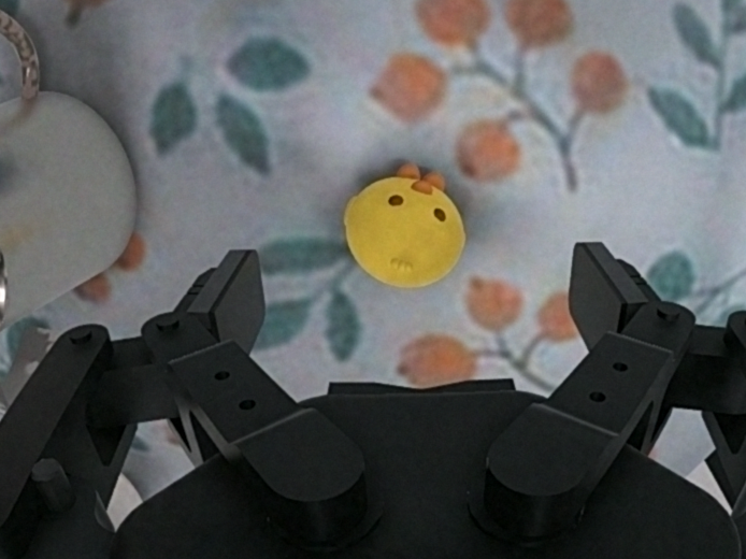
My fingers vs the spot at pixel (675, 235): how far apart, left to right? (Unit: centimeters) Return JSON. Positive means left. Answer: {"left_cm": -9.7}
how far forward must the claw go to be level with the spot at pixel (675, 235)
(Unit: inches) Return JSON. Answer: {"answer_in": 1.4}
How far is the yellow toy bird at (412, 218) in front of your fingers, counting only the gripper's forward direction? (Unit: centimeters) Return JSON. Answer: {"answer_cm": 0.6}
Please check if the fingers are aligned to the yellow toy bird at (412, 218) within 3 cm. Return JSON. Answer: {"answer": true}
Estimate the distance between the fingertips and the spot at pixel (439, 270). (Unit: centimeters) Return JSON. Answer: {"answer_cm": 0.9}
